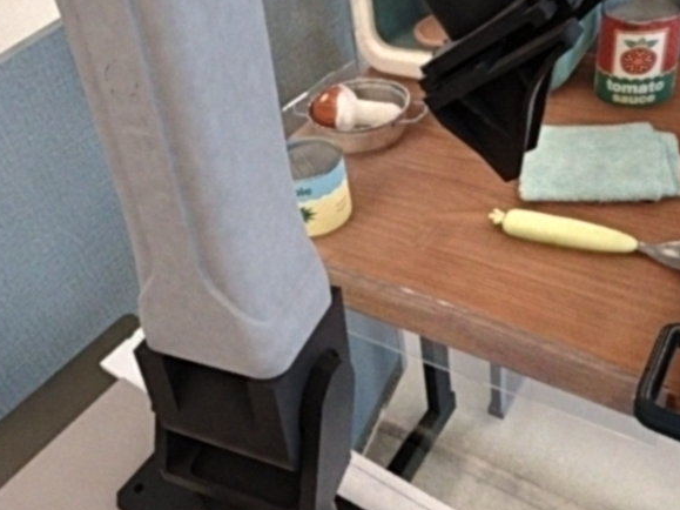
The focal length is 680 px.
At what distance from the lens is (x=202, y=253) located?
0.226 metres

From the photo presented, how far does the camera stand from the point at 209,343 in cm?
25.1

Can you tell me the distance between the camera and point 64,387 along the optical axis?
1.560ft

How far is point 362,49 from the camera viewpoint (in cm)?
74.3

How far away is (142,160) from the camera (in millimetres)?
210

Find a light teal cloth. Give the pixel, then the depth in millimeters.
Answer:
(587, 159), 558 millimeters

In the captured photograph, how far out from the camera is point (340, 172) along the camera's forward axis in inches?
20.99

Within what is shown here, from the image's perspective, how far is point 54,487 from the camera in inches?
15.89

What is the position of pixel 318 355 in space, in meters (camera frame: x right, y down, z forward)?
(-0.010, 0.040, 0.279)

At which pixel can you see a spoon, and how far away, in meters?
(554, 232), 0.496 meters

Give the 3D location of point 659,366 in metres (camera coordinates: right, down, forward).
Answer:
(0.162, 0.056, 0.369)

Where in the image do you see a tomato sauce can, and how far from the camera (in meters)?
(652, 18), 0.588 meters

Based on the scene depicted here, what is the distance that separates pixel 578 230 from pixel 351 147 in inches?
8.70

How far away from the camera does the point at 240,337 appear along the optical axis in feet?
0.791
